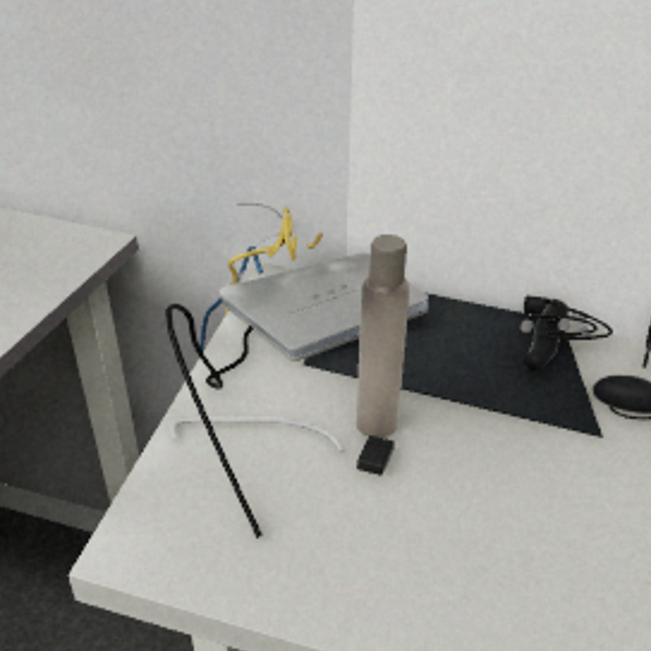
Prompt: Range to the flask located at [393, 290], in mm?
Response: 822 millimetres.

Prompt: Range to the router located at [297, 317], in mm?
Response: 1074 millimetres.

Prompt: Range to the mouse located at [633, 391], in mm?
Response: 959 millimetres.

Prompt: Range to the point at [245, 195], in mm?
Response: 1205 millimetres.

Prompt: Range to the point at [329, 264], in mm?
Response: 1155 millimetres.

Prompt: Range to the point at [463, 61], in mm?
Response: 1007 millimetres.

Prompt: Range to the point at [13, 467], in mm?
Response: 1755 millimetres.

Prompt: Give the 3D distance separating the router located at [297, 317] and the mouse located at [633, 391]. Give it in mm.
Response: 421 millimetres.

